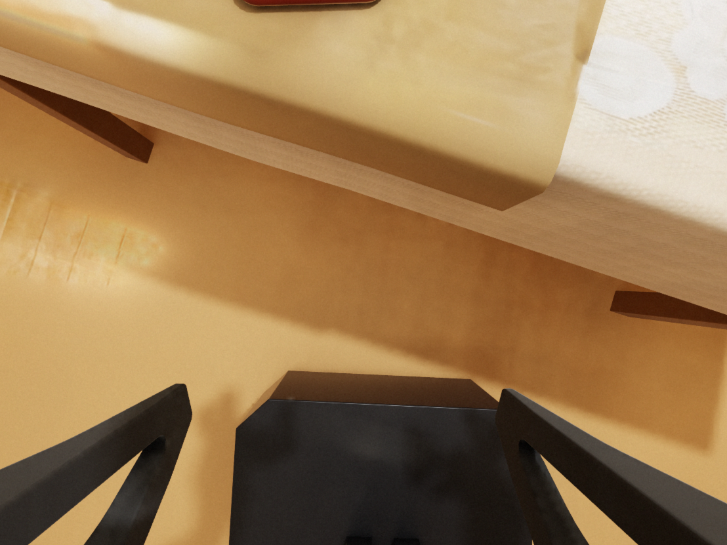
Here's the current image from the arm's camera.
Query: Of the point at 287,395 and the point at 361,8, which has the smaller depth?
Result: point at 361,8
Query: Which one is closer up, the point at 245,55 or the point at 510,439?
Result: point at 510,439
Query: If I'm looking through this camera, how far away is the point at 455,409 (millimeters)? Leave out the unit.
Result: 666
Query: Which of these is closer to the viewer: the point at 654,300 or the point at 379,138?
Result: point at 379,138
Query: Estimate how far the point at 510,439 lies from the point at 654,300 in the physical scene. (Unit: millimeters) Leave out the unit.
Result: 970
Query: Could you tell me how far apart the point at 455,409 and the point at 361,8 really are (millimeters)? Leave out the unit.
Result: 670
Query: what's the real distance the point at 245,55 to the point at 379,138
(Unit: millimeters) Leave out the unit.
Result: 81
